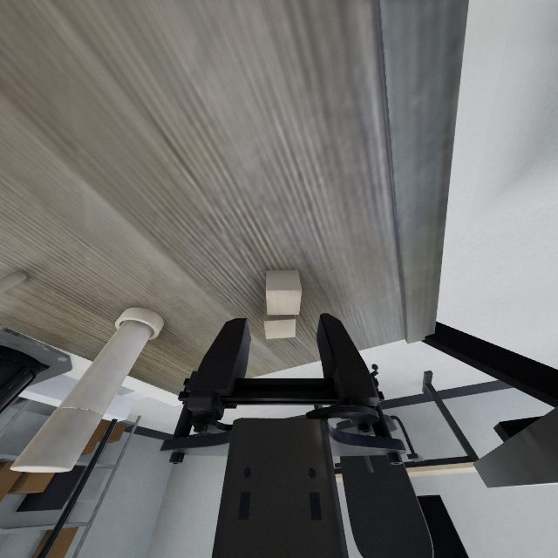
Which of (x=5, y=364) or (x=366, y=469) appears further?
(x=366, y=469)

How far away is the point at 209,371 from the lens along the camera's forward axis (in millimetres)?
89

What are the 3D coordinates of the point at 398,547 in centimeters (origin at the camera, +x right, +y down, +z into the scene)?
(67.7, 153.1, 102.7)

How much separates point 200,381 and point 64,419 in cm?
12.4

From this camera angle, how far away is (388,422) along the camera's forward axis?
1.484 metres

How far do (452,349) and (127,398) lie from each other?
0.678m

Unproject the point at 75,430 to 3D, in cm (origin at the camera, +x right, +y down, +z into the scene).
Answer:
(-13.8, 10.3, 12.2)

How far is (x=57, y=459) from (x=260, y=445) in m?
0.160

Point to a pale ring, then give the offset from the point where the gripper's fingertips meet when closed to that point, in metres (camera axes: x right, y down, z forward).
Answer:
[157, 322], offset (-0.135, 0.014, 0.068)

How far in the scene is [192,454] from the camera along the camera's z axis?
7.9 cm

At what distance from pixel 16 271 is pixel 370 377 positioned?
287 mm

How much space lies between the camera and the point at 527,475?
0.276 feet

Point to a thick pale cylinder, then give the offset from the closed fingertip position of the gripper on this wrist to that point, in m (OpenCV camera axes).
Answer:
(95, 395), offset (-0.143, 0.055, 0.010)

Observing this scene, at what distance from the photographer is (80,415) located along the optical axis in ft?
0.418

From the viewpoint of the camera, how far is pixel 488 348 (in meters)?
0.198

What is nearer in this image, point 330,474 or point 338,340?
point 330,474

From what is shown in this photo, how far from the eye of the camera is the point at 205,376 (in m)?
0.087

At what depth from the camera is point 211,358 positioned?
0.308 feet

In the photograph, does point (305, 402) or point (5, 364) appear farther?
point (5, 364)
